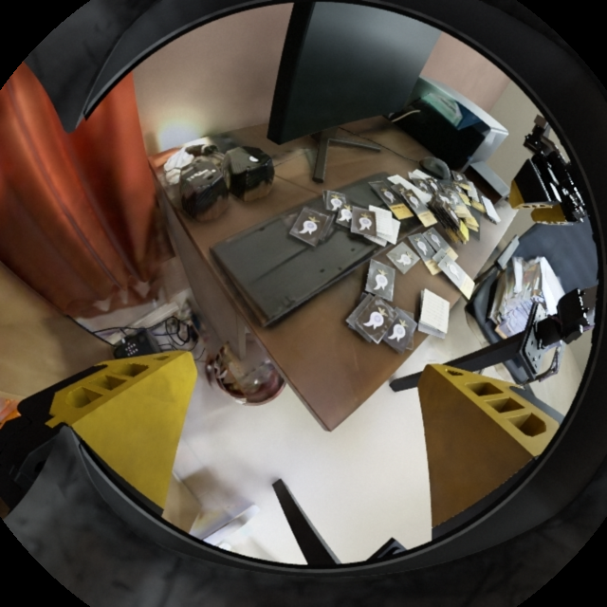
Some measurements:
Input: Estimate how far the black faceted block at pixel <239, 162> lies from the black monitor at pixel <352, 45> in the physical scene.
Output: 25.1 cm
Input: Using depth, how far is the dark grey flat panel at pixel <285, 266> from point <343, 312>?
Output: 9.6 cm
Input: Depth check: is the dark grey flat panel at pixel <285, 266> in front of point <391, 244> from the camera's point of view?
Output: Yes
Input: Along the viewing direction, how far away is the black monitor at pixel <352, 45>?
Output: 22.8 cm
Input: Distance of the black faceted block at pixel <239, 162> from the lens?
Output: 32.5 cm
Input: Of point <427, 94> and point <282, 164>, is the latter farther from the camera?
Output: No
